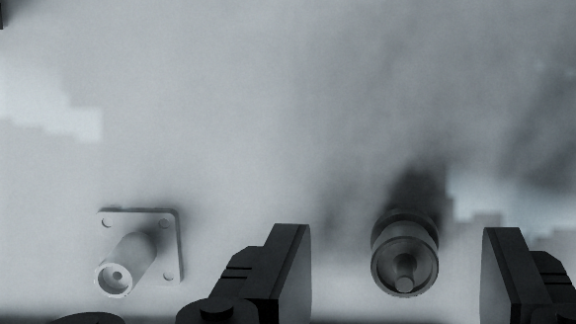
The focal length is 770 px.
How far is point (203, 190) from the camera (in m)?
0.165
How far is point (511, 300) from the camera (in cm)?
12.2
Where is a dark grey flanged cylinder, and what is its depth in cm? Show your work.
Position in the image: (402, 245)
Opposite edges: (405, 207), (405, 298)
Size in the image = 298 - 207 = 91 px
True size ≈ 1.9 cm
Depth = focal length * true size / size in the image = 770 * 1.9 / 91 = 16.1 cm
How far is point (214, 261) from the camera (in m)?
0.171
